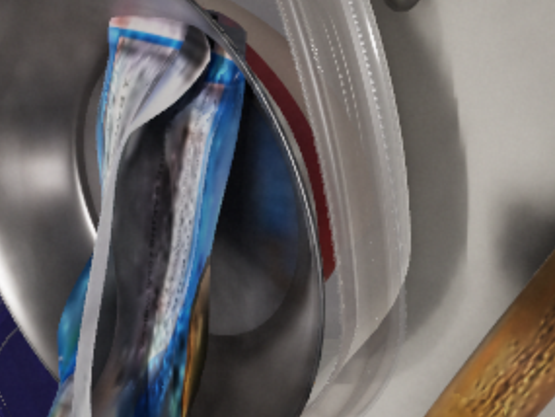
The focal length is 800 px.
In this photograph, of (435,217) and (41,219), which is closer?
(435,217)

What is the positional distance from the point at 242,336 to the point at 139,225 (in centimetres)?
4.5

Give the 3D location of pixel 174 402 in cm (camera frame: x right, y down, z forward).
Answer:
(-2.5, 4.7, 19.7)

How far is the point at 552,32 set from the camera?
181mm

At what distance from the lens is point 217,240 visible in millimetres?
210

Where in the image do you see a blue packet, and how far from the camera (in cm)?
[176, 113], 18.6 cm

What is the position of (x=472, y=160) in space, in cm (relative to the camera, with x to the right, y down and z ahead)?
(5.1, -1.2, 20.5)

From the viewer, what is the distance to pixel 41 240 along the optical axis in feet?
0.804

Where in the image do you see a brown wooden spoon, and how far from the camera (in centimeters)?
(540,330), 19.2 centimeters

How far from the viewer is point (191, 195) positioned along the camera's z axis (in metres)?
0.186

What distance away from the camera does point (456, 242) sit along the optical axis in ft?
0.709

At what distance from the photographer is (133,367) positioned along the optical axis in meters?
0.196

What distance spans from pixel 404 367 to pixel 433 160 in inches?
2.71

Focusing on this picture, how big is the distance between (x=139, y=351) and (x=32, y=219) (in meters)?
0.070

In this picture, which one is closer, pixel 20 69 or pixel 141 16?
pixel 141 16

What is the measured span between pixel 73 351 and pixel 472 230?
4.29 inches

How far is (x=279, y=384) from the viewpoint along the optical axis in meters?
0.189

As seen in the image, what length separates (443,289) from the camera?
0.224 meters
